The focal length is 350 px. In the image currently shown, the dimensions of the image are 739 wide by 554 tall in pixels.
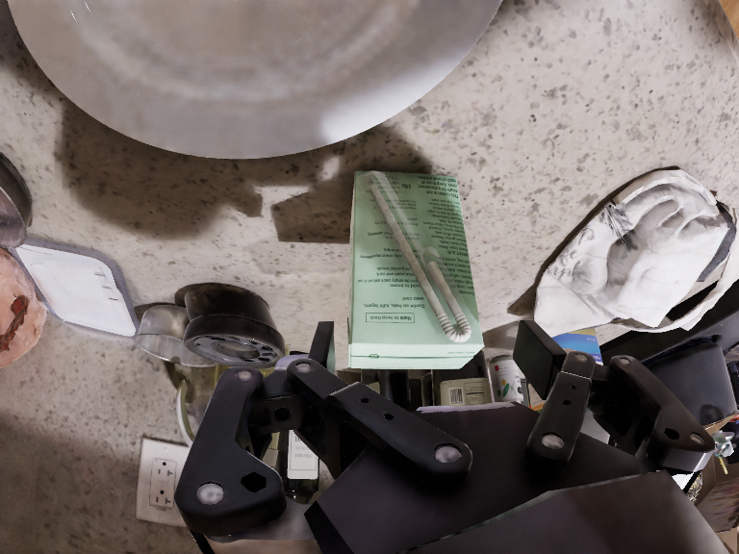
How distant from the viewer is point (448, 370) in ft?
1.465

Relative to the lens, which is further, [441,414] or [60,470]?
[60,470]

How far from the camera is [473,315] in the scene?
162 millimetres

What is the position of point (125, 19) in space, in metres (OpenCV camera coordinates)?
(-0.113, -0.119, 0.105)

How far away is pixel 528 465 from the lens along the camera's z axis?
6.9 cm

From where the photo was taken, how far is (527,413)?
0.089 meters

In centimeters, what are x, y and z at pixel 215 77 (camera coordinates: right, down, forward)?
(-7.4, -9.5, 13.9)

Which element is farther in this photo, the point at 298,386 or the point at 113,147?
the point at 113,147

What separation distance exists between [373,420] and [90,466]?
0.489 meters

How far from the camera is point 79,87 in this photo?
11.6 centimetres

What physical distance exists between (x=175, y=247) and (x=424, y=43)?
0.247 meters

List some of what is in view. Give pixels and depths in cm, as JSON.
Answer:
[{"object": "green carton", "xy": [416, 274], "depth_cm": 16.5}, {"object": "glass pitcher", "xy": [187, 436], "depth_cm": 34.8}, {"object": "black cylinder", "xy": [224, 321], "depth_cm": 28.1}, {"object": "white rectangular slab", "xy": [57, 280], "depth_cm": 28.8}, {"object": "white striped cloth", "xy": [578, 287], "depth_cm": 28.7}]

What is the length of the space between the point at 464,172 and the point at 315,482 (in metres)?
0.397

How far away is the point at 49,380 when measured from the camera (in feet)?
1.108

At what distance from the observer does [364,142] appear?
0.615 feet

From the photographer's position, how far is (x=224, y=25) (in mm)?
119

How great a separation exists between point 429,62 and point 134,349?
1.654ft

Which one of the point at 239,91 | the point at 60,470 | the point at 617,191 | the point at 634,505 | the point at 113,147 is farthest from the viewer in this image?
the point at 60,470
